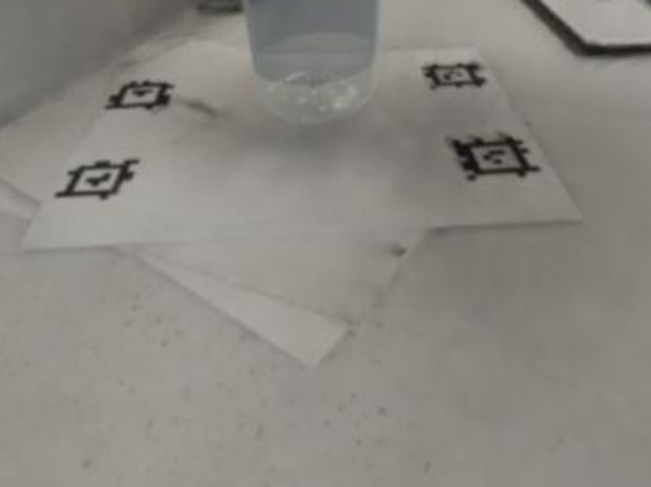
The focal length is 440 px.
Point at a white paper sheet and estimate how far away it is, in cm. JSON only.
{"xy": [422, 139], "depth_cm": 26.1}
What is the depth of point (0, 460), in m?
0.152
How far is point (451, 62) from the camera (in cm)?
32.7
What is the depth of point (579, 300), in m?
0.182
